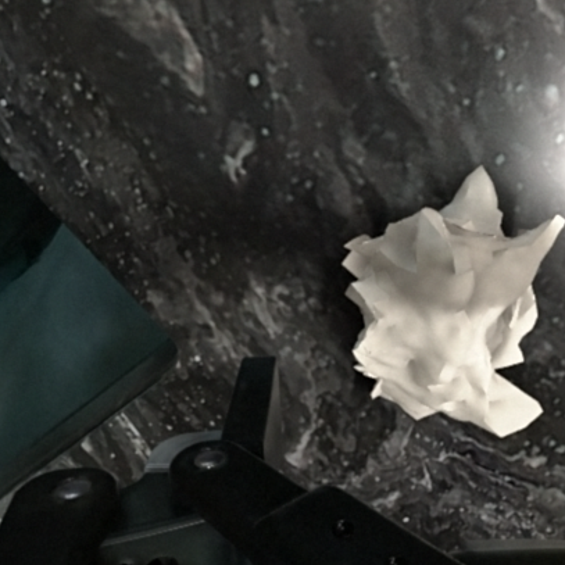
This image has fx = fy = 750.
**Question:** Estimate the camera's range to the point at 425,85.
(A) 8.8 cm
(B) 21.1 cm
(C) 32.7 cm
(D) 13.6 cm
**Answer:** (B) 21.1 cm

**Question:** Is the point at 38,340 nearer the camera than the point at 318,354, or is it the reverse?
(A) the point at 38,340
(B) the point at 318,354
**Answer:** (B) the point at 318,354

**Question:** Tell me how much more distant the point at 147,329 is than the point at 107,203.
(A) 11.5 cm
(B) 23.6 cm
(C) 5.6 cm
**Answer:** (B) 23.6 cm

**Question:** How far does the point at 537,340 lie from the point of view of this shot?
(A) 38.6 cm
(B) 63.6 cm
(C) 23.4 cm
(D) 14.2 cm
**Answer:** (C) 23.4 cm

